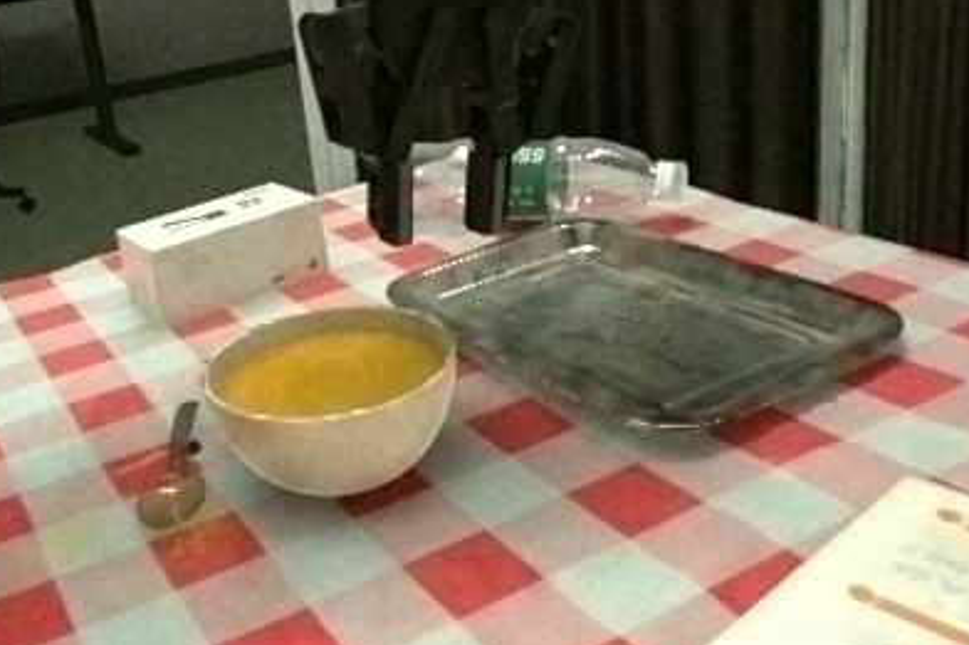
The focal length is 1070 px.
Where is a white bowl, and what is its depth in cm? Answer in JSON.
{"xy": [357, 458], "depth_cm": 44.0}
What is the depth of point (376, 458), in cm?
44.3
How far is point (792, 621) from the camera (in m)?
0.308
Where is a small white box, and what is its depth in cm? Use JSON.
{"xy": [211, 275], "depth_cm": 68.8}
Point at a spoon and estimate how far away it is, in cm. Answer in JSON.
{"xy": [186, 485], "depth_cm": 48.9}
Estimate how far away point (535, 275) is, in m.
0.681
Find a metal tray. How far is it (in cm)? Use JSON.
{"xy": [760, 342], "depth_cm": 55.6}
